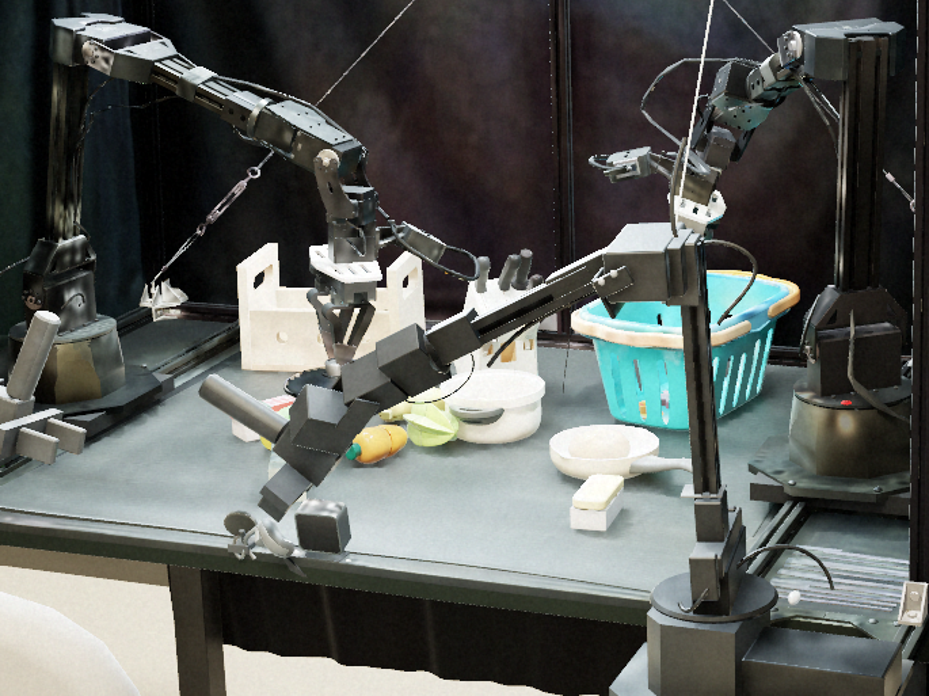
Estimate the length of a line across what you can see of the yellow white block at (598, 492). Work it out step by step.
True size ≈ 4.3 cm
Opposite edges: (576, 492), (618, 492)
Size in pixels = 618 − 576 = 42 px
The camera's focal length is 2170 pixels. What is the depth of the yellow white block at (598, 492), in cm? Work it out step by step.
Distance = focal length × true size ÷ size in pixels = 2170 × 4.3 ÷ 42 = 222.2 cm
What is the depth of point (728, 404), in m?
2.470
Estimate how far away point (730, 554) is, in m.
1.715
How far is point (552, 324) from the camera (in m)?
2.768
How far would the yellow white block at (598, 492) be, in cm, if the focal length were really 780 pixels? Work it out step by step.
Distance = focal length × true size ÷ size in pixels = 780 × 4.3 ÷ 42 = 79.9 cm
